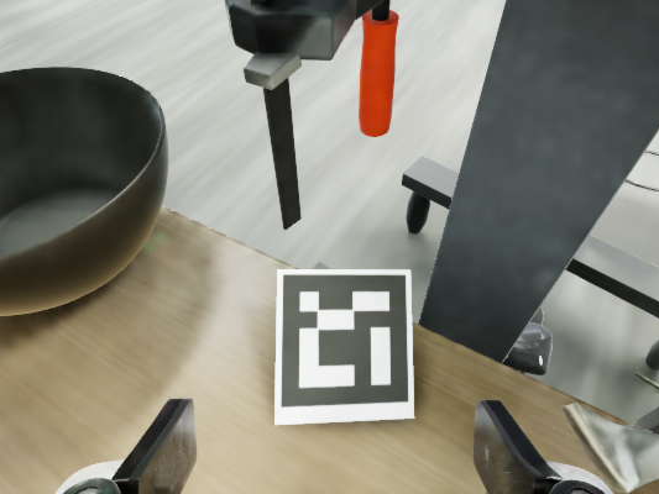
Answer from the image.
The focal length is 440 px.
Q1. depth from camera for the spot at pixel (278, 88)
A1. 234 mm

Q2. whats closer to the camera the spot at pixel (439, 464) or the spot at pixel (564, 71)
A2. The spot at pixel (439, 464)

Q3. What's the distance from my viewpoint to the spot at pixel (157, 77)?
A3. 1529 mm

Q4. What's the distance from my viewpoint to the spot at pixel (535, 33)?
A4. 239 mm

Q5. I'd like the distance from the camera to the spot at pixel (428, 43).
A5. 1644 mm

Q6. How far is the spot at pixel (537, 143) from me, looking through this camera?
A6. 278 mm

